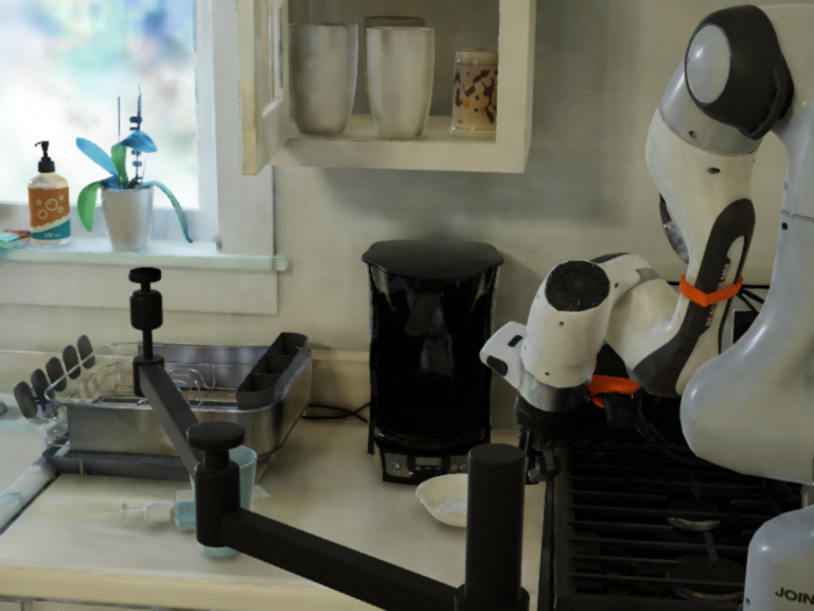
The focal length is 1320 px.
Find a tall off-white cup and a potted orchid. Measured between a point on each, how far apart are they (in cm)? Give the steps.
Tall off-white cup: at (391, 59), depth ≈ 179.0 cm
Potted orchid: at (135, 217), depth ≈ 217.4 cm
Difference in the image plane ≈ 46.7 cm
Depth difference = 217.4 - 179.0 = 38.4 cm
Total distance = sqrt(difference in the image plane^2 + depth difference^2) = sqrt(46.7^2 + 38.4^2) = 60.5 cm
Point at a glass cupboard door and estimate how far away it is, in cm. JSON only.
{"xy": [269, 134], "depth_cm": 161.8}
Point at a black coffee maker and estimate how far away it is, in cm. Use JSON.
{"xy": [411, 307], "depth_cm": 191.4}
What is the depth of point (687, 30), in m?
2.018
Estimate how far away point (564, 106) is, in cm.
207.1
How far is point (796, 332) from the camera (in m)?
1.139
